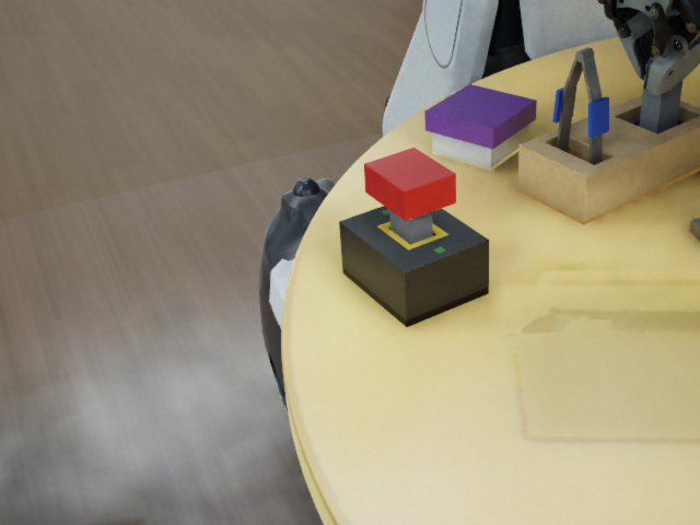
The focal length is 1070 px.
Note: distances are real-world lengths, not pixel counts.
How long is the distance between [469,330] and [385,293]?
0.197 feet

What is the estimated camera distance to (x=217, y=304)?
2064 mm

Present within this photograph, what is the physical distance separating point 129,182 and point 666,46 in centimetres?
190.6

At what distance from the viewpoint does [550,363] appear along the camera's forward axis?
64.8cm

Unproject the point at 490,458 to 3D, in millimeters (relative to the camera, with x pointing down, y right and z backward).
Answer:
(106, 76, -581)

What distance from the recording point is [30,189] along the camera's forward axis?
2.522 m

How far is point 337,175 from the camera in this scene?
249.1 cm

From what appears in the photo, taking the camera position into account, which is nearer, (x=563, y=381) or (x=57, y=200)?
(x=563, y=381)

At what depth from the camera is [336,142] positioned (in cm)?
264.0

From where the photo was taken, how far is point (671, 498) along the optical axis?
1.799 feet

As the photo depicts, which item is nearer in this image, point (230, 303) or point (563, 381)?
point (563, 381)

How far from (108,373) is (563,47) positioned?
1.096m

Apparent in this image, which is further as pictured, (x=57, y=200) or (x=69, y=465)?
(x=57, y=200)

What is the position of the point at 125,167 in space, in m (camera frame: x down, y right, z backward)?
(-0.229, -0.544, -2.591)

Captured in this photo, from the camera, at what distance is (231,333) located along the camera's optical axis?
1981mm

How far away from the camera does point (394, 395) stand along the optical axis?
2.071 feet

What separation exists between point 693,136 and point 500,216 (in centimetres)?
16.3
